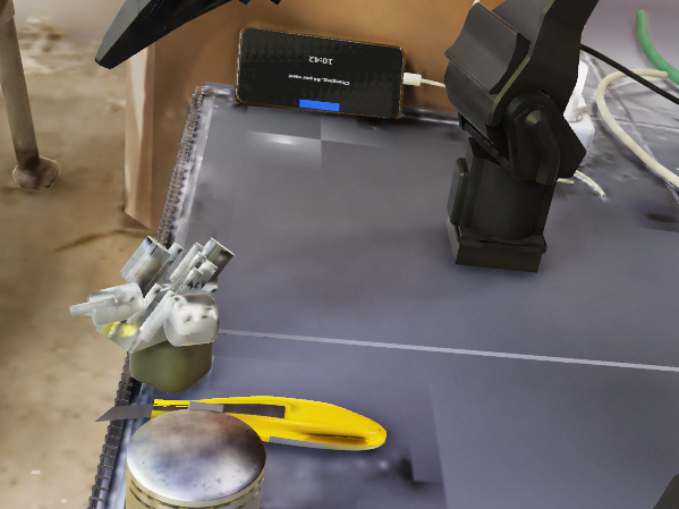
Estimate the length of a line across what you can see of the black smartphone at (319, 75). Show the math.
Actual size ~ 6.9 cm
Edge pixels: (317, 112), (323, 36)
Apparent size = sqrt((323 - 317)**2 + (112 - 36)**2) = 76 px
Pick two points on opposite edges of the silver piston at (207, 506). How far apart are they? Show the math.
Actual size ~ 5.7 cm
Edge pixels: (124, 503), (260, 508)
Apparent size = sqrt((260 - 124)**2 + (508 - 503)**2) = 136 px
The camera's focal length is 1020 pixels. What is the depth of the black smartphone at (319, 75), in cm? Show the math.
Depth = focal length * actual size / apparent size = 1020 * 6.9 / 76 = 92.6 cm
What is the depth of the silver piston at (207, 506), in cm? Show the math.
Depth = focal length * actual size / apparent size = 1020 * 5.7 / 136 = 42.8 cm
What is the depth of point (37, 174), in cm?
101.0
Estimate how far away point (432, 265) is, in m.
0.72
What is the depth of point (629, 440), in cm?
59.4
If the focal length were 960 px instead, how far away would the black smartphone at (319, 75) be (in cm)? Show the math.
Depth = focal length * actual size / apparent size = 960 * 6.9 / 76 = 87.2 cm
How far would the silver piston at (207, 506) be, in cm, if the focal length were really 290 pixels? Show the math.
Depth = focal length * actual size / apparent size = 290 * 5.7 / 136 = 12.2 cm
